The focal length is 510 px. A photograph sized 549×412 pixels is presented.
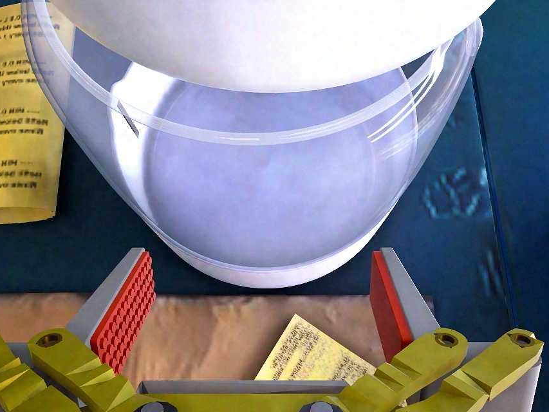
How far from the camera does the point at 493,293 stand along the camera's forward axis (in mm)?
331

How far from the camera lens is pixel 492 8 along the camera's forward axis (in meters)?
0.398

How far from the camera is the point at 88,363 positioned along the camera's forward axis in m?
0.126

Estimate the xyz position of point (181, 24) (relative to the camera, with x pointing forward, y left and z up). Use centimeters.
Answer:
(11.5, 2.1, 4.1)

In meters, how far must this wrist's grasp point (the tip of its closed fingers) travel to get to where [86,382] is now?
0.101

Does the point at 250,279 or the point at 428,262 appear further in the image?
the point at 428,262

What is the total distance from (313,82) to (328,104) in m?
0.237

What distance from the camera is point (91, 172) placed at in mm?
362

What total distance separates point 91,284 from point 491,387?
0.919 ft

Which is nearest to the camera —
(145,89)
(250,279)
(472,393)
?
(472,393)

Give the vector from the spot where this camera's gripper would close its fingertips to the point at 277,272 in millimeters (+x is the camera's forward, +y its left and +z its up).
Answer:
(54, -6, -12)

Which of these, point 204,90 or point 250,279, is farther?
point 204,90

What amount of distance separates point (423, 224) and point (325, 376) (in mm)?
121

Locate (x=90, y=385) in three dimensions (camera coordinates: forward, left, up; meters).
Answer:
(0.119, 0.042, -0.041)

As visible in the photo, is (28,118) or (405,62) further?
(28,118)

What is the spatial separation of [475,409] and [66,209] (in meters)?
0.309

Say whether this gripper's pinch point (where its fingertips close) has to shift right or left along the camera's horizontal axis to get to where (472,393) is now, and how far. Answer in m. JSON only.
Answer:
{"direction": "right", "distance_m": 0.048}

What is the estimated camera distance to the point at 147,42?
127mm

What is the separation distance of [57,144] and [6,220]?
2.53 inches

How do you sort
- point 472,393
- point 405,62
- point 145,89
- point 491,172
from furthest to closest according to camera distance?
1. point 491,172
2. point 145,89
3. point 405,62
4. point 472,393

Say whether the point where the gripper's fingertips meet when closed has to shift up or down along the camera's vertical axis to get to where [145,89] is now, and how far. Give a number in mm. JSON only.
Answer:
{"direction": "up", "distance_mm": 96}

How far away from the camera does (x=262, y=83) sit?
0.135 m

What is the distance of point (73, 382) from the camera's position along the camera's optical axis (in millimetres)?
119

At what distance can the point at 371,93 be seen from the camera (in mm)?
349

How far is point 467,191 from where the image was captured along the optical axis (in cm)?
35.3

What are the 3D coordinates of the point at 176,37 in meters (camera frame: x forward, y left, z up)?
(0.120, 0.023, 0.040)

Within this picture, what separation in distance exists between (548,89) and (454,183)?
0.108 metres
